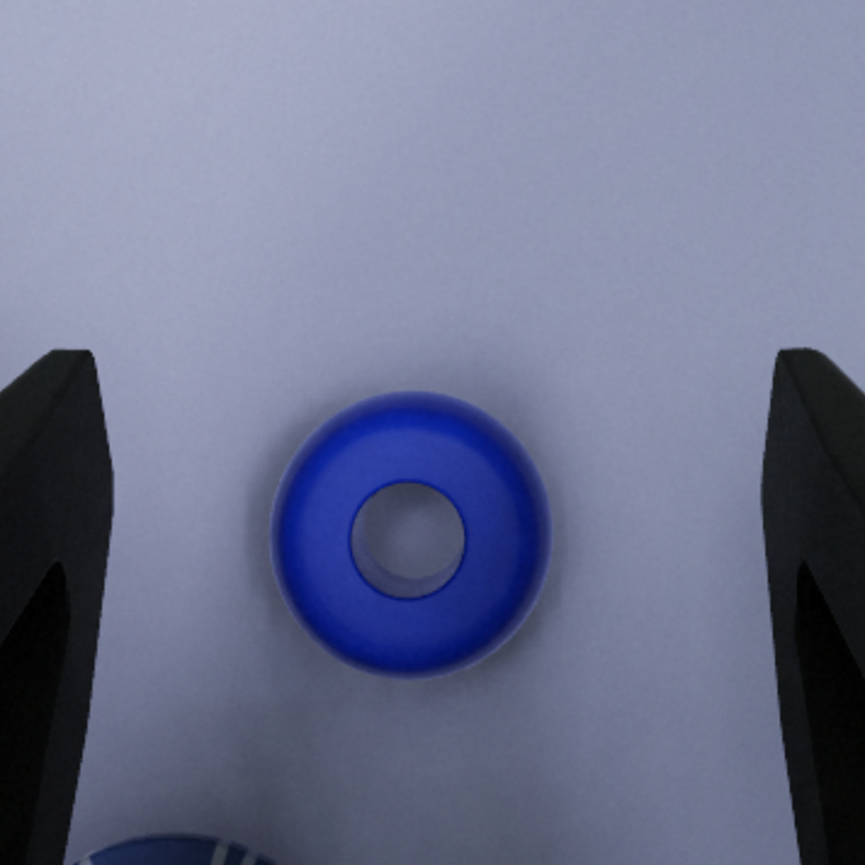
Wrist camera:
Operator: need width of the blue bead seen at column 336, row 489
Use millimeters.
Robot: 27
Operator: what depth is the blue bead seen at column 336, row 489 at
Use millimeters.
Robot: 175
